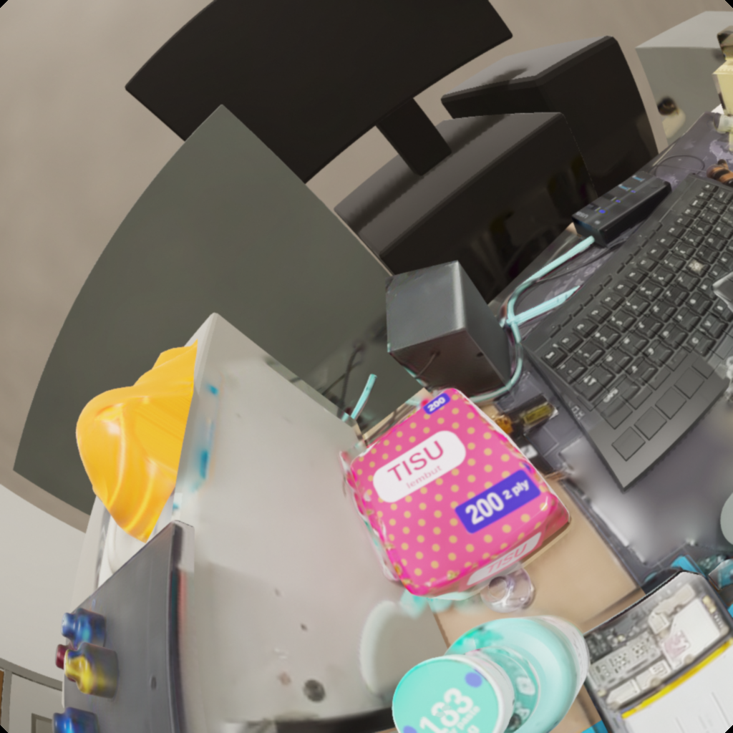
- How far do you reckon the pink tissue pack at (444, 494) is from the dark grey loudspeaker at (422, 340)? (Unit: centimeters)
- 9.6 centimetres
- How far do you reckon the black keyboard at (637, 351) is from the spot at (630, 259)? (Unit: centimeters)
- 9.1 centimetres
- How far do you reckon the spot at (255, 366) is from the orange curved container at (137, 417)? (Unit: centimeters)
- 12.8 centimetres
